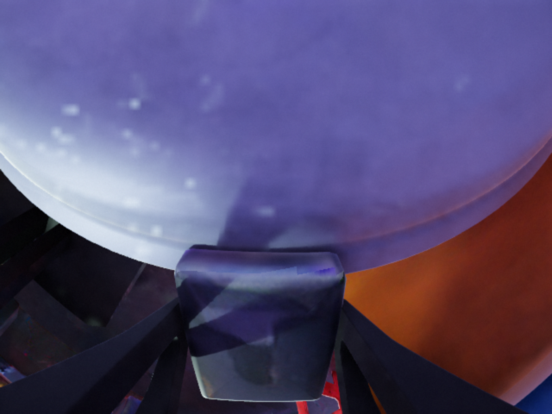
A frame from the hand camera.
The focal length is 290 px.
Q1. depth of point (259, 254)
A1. About 9.0 centimeters from the camera.

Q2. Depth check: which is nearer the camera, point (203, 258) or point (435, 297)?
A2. That's point (203, 258).

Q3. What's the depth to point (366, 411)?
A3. Point (366, 411) sits about 6.8 centimeters away.

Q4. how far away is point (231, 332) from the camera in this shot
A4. Looks like 8.5 centimeters.

